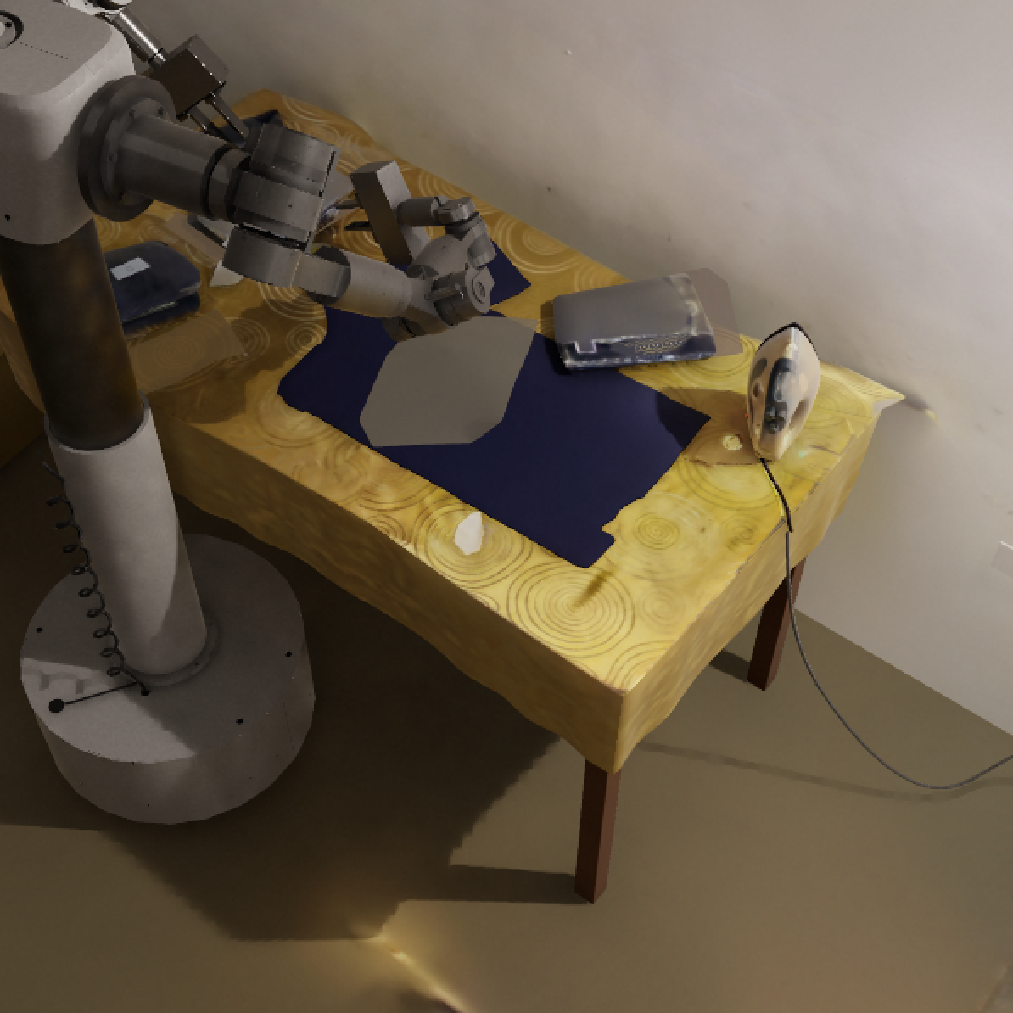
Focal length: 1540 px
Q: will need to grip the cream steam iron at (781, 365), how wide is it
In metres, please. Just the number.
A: 0.11
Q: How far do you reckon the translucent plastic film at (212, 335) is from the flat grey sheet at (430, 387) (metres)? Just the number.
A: 0.39
